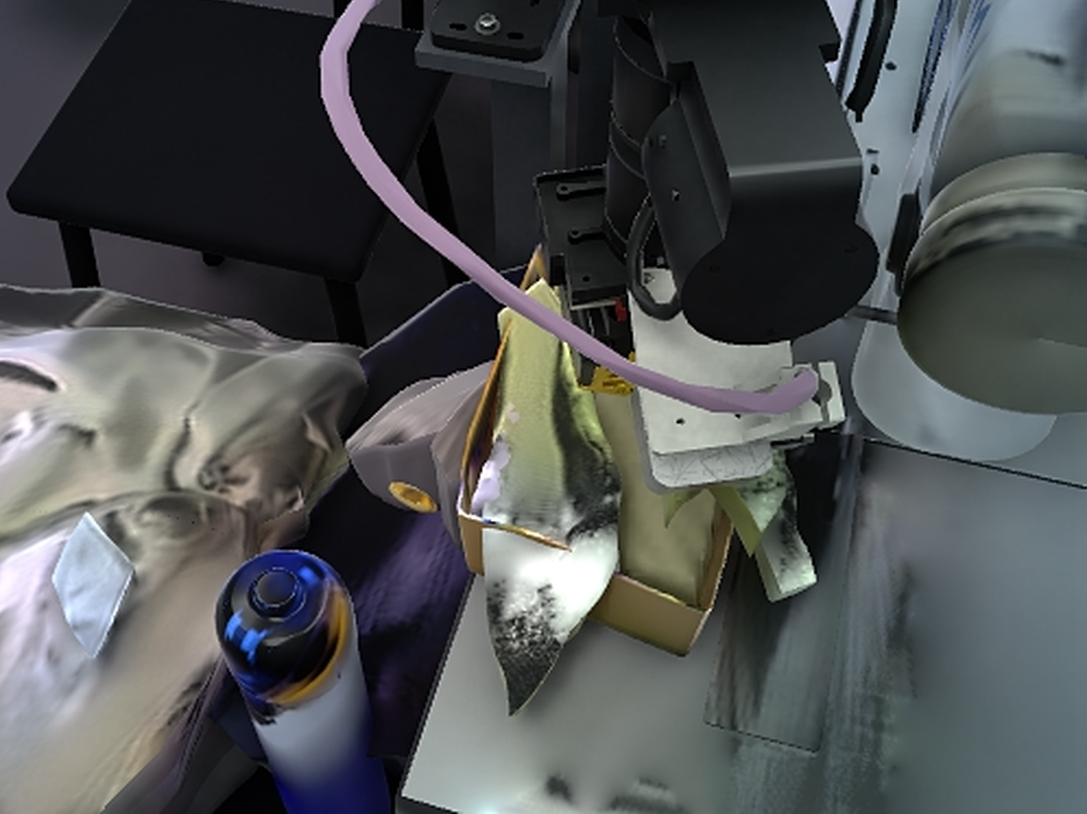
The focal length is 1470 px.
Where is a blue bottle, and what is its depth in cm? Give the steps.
Location: (308, 710)
Edges: (244, 698), (364, 675)
Size in the image = sqrt((364 - 244)**2 + (698 - 675)**2) = 122 px
Actual size ~ 6.9 cm
Depth = focal length * actual size / size in the image = 1470 * 6.9 / 122 = 83.1 cm
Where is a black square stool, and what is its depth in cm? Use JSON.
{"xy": [230, 88], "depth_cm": 137.4}
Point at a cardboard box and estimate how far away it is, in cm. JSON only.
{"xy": [638, 601], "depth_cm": 63.4}
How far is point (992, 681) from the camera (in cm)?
62.9
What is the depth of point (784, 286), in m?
0.421
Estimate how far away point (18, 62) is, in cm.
204.9
